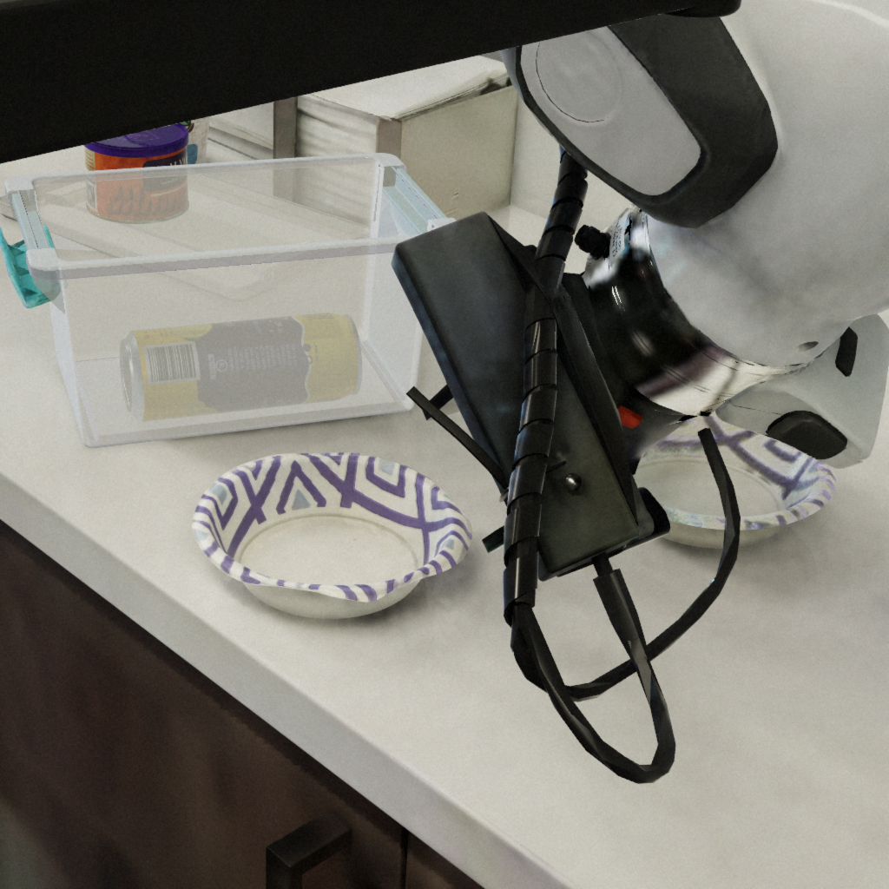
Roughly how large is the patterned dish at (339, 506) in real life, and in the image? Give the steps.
Physical size ~ 15.1 cm
Opposite edges: (193, 535), (472, 535)
Apparent size = 472 - 193 = 279 px
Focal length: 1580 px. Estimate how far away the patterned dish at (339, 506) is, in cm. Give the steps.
Distance = focal length * physical size / apparent size = 1580 * 15.1 / 279 = 85.5 cm
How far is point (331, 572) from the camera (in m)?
0.88
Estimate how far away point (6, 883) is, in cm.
123.6
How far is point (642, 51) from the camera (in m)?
0.47
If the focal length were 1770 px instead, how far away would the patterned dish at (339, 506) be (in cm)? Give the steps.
Distance = focal length * physical size / apparent size = 1770 * 15.1 / 279 = 95.8 cm
